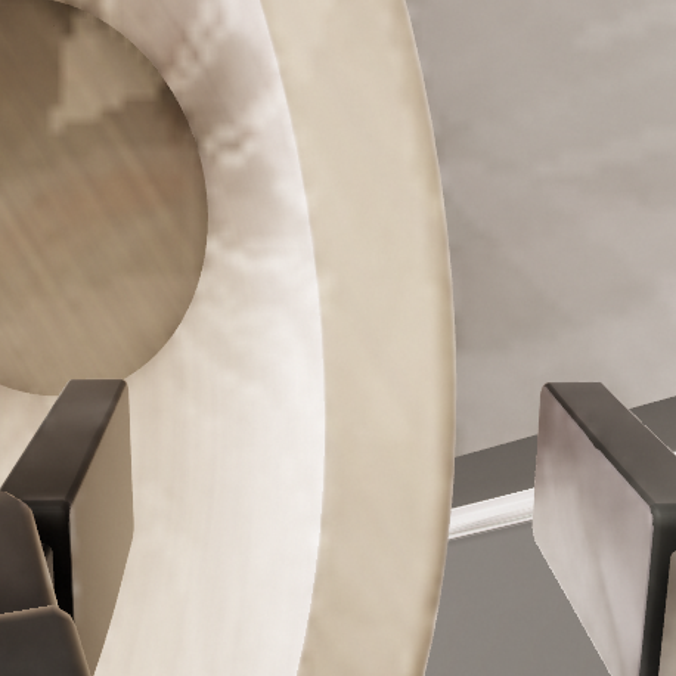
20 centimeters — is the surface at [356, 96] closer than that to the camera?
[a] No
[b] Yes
[b] Yes

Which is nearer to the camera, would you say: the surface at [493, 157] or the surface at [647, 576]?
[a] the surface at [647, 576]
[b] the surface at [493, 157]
[a] the surface at [647, 576]

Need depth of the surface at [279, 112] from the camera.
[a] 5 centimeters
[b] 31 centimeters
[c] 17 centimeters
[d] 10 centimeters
[c] 17 centimeters

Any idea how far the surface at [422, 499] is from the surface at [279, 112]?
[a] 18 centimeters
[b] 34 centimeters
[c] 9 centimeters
[c] 9 centimeters

